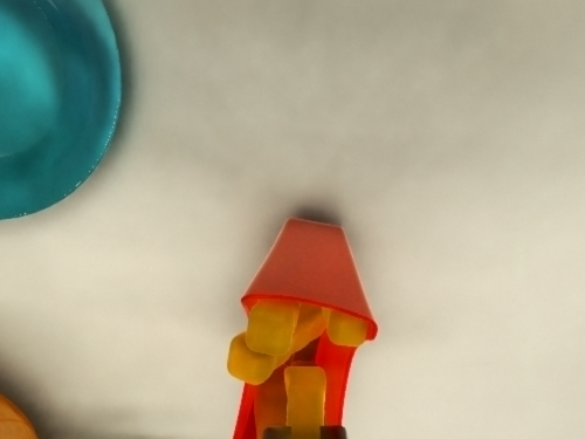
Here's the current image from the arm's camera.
Straight-line distance, the fry seen at (275, 331) to point (131, 242)?
[A] 96 mm [B] 46 mm
Answer: A
Pick the farther one: point (131, 242) or the fry seen at (275, 331).
[A] the fry seen at (275, 331) [B] point (131, 242)
Answer: B
Which is at less depth: point (215, 63) or point (119, 426)?
[A] point (215, 63) [B] point (119, 426)
Answer: A
